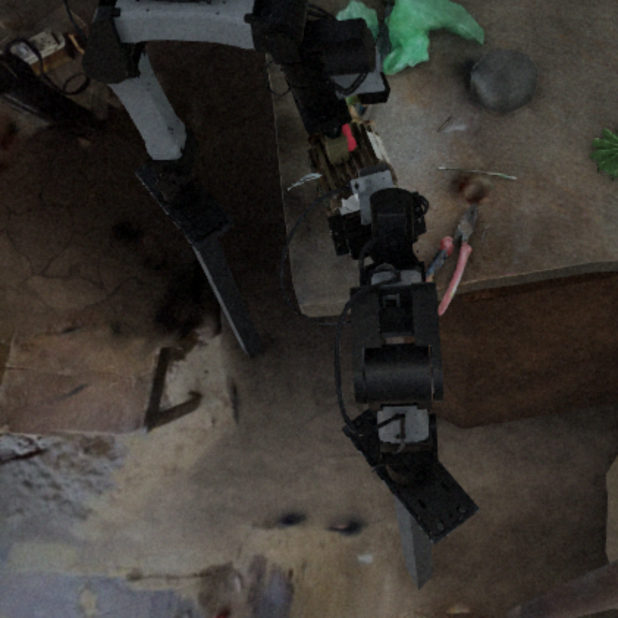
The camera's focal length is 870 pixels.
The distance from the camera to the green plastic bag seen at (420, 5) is 1.6 meters.
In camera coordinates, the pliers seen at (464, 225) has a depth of 1.4 meters.
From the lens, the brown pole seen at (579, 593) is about 1.2 meters away.
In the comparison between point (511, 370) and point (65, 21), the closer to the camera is point (511, 370).
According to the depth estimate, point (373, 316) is 0.9 meters from the camera.
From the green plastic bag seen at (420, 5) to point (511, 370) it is 0.7 meters.
